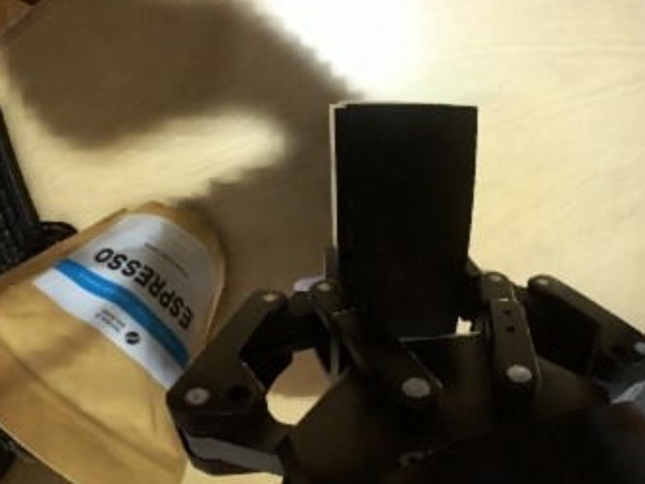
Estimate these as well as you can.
How much distance lies between the brown coffee bag at 49,365 and point 353,286, point to point?
Roughly 163 millimeters in a straight line.
I want to know how far the brown coffee bag at 49,365 is from the camera.
Close to 147 millimeters.
Compute the depth of point 593,182 in camera coordinates.
I'd estimate 302 millimeters.
